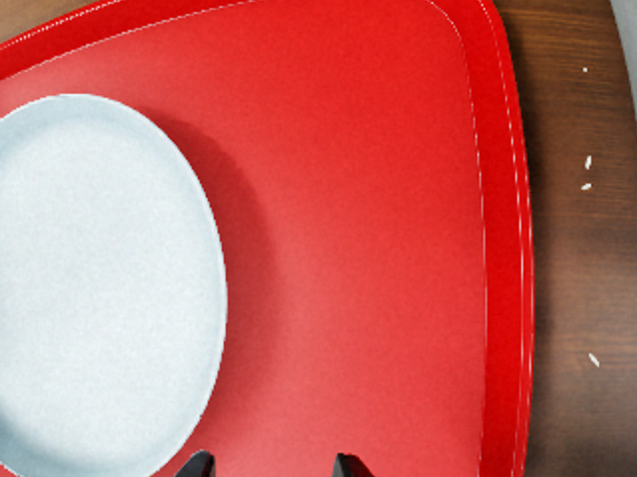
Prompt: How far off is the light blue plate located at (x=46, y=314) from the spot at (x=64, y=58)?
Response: 13.3 cm.

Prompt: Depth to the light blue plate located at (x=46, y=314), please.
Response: 19.9 cm.

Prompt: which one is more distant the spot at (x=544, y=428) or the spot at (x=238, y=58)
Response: The spot at (x=238, y=58).

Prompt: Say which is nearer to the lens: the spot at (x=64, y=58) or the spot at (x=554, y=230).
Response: The spot at (x=554, y=230).

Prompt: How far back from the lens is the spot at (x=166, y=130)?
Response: 19.6 cm.

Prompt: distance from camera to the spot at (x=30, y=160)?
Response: 20.5 cm.

